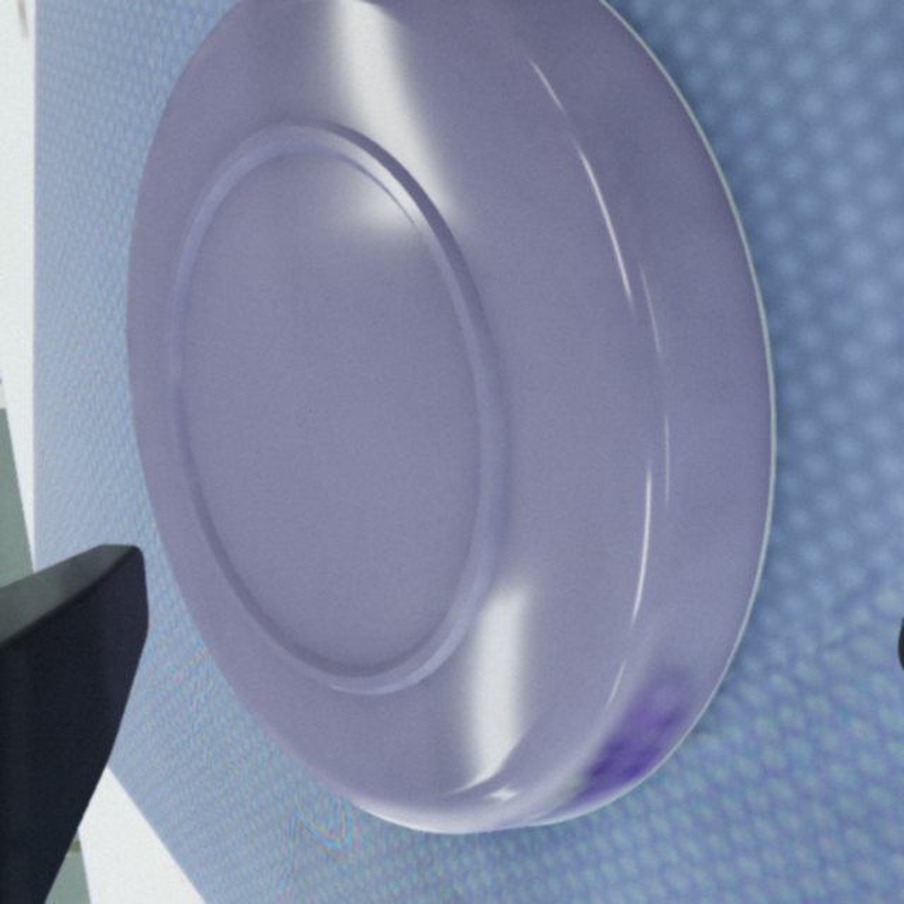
[INFO] point (794, 797) offset from gripper (L/R): 45 mm right.
[INFO] end effector tip to the plate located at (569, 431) distance: 48 mm.
[INFO] TCP to point (397, 476) along tool axis: 75 mm.
[INFO] lateral gap from the fingertips to point (397, 476): 18 mm left.
[INFO] side offset from the fingertips to point (444, 157): 9 mm left.
[INFO] remaining end effector advance to point (444, 157): 73 mm.
